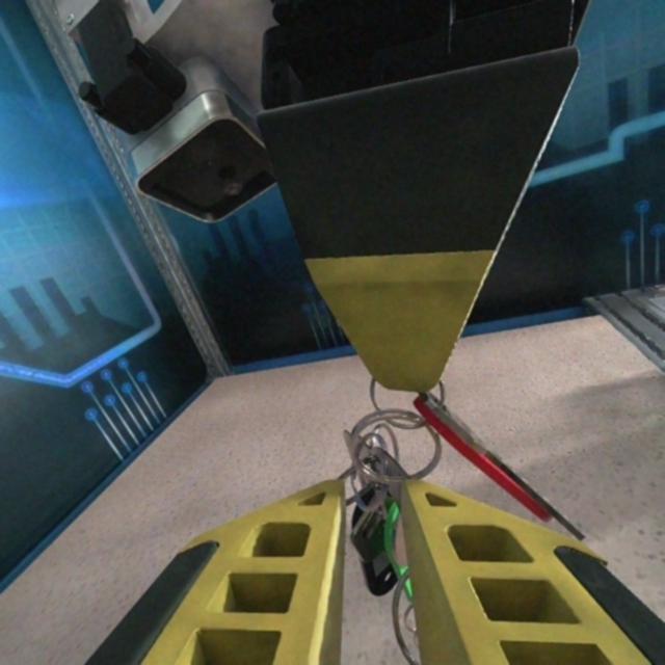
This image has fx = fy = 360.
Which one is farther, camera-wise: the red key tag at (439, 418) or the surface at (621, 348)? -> the surface at (621, 348)
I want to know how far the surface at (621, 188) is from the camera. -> roughly 514 millimetres
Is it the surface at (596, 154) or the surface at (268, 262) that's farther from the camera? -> the surface at (268, 262)
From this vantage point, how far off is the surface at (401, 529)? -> roughly 136 millimetres
